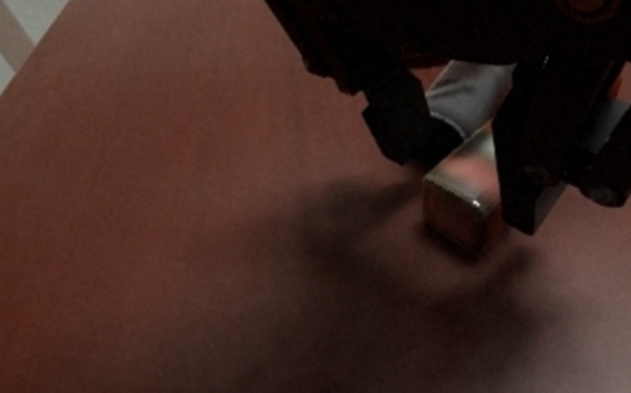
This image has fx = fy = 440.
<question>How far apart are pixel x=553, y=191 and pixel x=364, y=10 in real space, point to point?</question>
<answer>~6 cm</answer>
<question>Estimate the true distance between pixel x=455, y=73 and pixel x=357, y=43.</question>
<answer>~6 cm</answer>
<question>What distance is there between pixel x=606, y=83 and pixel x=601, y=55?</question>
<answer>~3 cm</answer>
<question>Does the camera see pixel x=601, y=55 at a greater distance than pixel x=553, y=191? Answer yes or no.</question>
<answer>no</answer>
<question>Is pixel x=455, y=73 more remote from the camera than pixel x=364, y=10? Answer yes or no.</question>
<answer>yes</answer>
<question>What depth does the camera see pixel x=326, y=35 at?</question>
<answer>~9 cm</answer>
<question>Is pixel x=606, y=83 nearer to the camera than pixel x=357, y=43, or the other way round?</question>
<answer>pixel x=606, y=83</answer>
